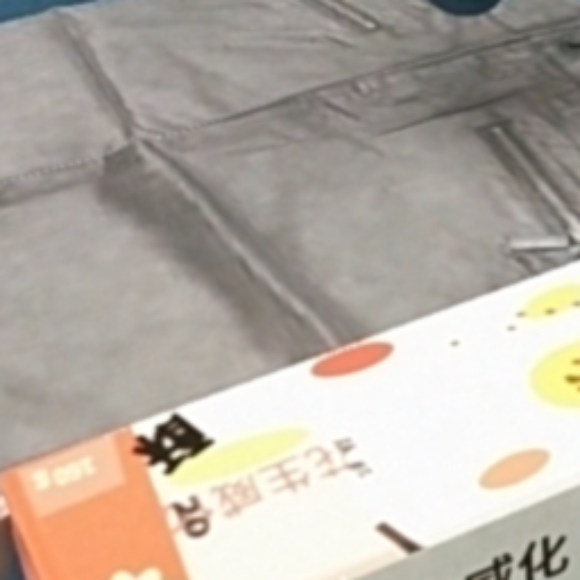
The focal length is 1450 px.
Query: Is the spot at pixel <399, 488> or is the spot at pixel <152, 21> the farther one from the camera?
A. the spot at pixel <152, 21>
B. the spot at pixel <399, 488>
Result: A. the spot at pixel <152, 21>
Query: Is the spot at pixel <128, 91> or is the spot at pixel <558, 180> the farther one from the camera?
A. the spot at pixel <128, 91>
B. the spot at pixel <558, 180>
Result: A. the spot at pixel <128, 91>
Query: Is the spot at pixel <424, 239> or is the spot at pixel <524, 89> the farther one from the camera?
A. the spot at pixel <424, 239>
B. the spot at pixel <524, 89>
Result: B. the spot at pixel <524, 89>
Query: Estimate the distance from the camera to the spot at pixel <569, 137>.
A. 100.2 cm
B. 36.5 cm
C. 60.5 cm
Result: C. 60.5 cm
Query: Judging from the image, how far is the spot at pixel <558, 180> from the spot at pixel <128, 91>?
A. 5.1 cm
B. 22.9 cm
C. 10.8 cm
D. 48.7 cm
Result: B. 22.9 cm
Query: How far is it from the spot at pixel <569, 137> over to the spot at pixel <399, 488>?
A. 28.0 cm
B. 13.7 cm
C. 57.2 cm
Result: A. 28.0 cm
